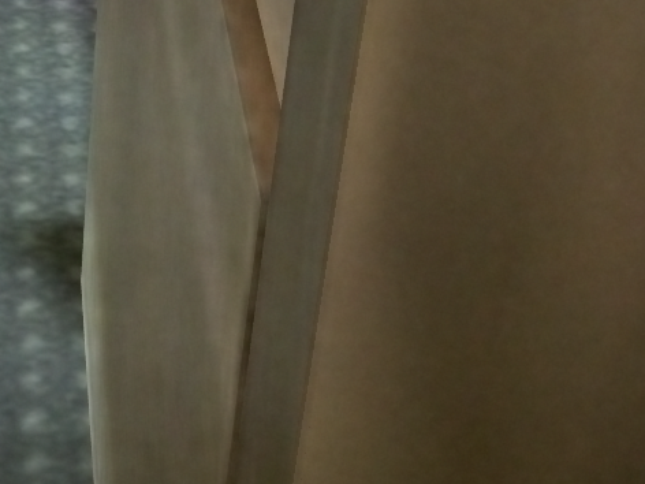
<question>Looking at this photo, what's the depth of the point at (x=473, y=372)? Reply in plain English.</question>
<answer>Looks like 26.5cm.</answer>
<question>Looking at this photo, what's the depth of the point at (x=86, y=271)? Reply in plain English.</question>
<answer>Looks like 76.2cm.</answer>
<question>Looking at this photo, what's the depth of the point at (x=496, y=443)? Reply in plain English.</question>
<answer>Looks like 27.4cm.</answer>
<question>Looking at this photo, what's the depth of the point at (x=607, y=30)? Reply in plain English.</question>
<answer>Looks like 23.3cm.</answer>
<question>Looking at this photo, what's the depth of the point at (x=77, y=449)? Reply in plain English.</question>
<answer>Looks like 80.4cm.</answer>
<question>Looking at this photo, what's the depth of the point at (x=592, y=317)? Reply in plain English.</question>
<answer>Looks like 26.1cm.</answer>
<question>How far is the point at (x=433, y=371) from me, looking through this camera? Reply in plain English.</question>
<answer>The camera is 26.3cm from the point at (x=433, y=371).</answer>
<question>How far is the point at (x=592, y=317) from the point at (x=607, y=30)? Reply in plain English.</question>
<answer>roughly 4.7cm</answer>
